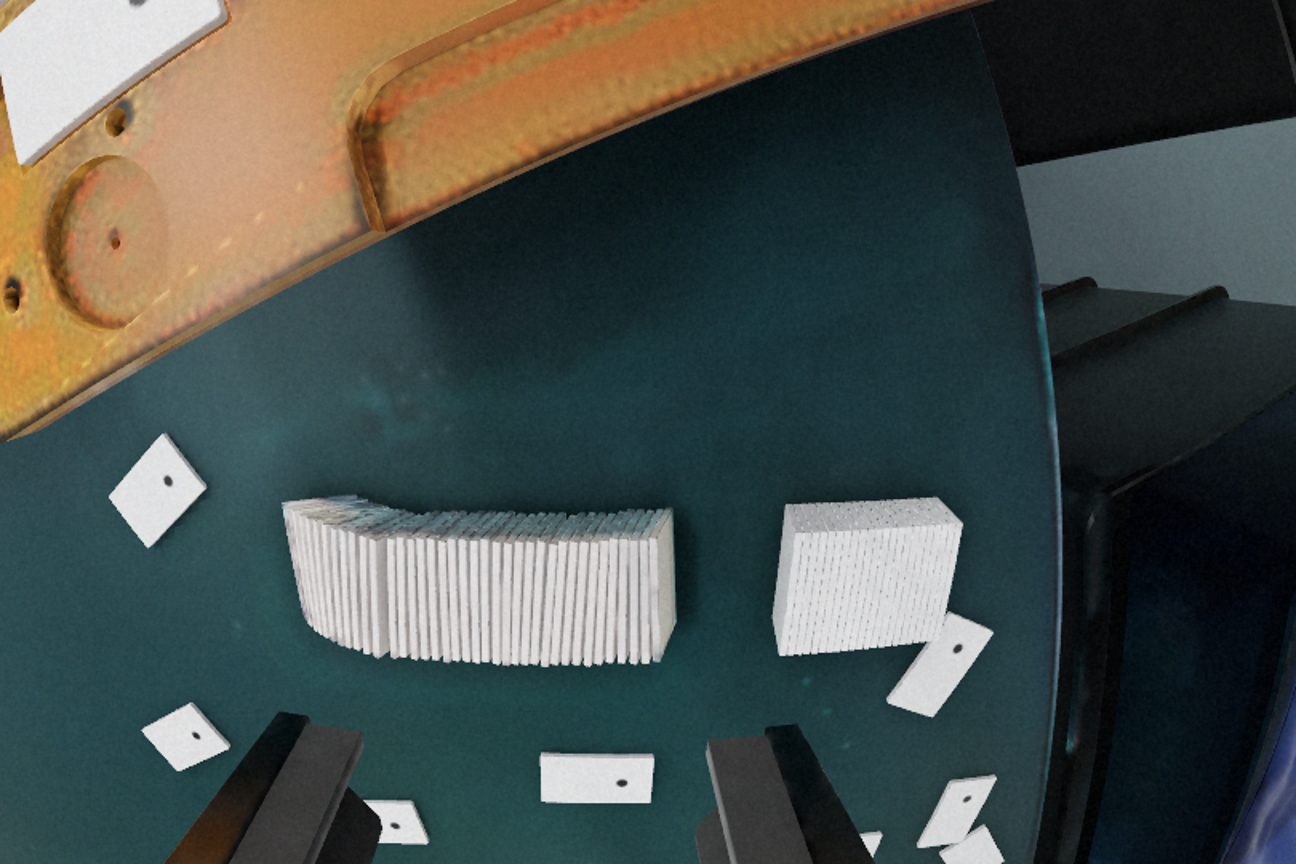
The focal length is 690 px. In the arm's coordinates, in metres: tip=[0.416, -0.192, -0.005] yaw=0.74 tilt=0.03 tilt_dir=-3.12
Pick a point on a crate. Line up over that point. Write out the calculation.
Crate: pixel (1194, 640)
Spot straight below the gripper: (564, 549)
Error right in the image ≈ 0.305 m
Error up in the image ≈ -0.109 m
Image right, in the arm's axes = (cos(yaw), sin(yaw)) = (cos(0.74), sin(0.74)) = (0.738, 0.674)
Image up, in the arm's axes = (-sin(yaw), cos(yaw)) = (-0.674, 0.738)
Move = error right × image right + error up × image up = 0.305 × (0.738, 0.674) + (-0.109) × (-0.674, 0.738) = (0.299, 0.125) m
New position = tip + move = (0.416, -0.192) + (0.299, 0.125) = (0.715, -0.067) m
Distance to move = √(0.299² + 0.125²) = 0.324 m
Lined up before moving (within 0.02 m)? 0.324 ≥ 0.02, so no
